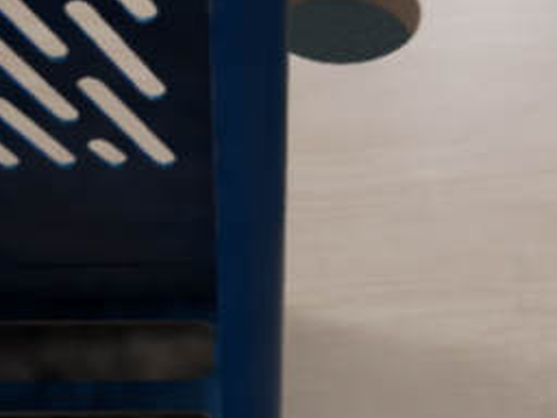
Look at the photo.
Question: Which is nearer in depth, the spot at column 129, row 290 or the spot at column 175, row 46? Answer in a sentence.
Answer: The nearer one is the spot at column 175, row 46.

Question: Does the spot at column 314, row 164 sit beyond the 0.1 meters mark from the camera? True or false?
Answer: True.

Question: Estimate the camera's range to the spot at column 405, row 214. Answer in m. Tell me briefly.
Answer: Close to 0.275 meters.

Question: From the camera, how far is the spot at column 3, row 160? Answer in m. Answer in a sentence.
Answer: I'd estimate 0.284 meters.

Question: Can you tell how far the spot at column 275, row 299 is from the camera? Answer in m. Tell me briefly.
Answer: Depth: 0.045 meters.

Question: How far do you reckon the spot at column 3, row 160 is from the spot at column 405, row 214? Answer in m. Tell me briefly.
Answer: approx 0.111 meters

